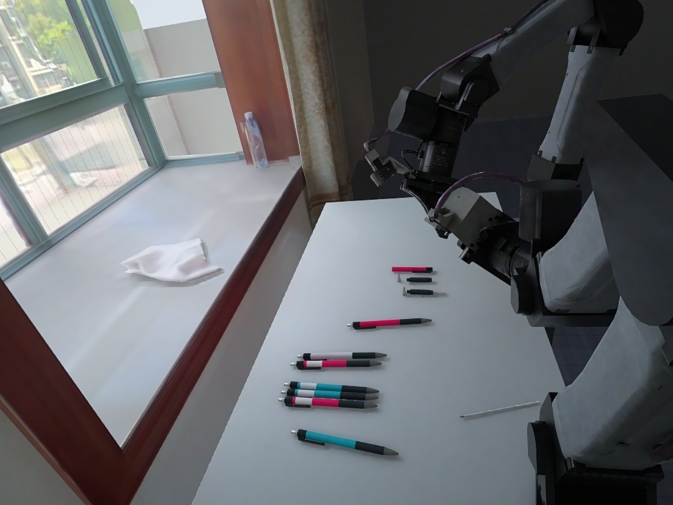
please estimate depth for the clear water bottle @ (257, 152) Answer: 1769mm
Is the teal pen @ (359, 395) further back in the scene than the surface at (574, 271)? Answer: yes
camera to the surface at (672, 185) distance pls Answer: 145mm
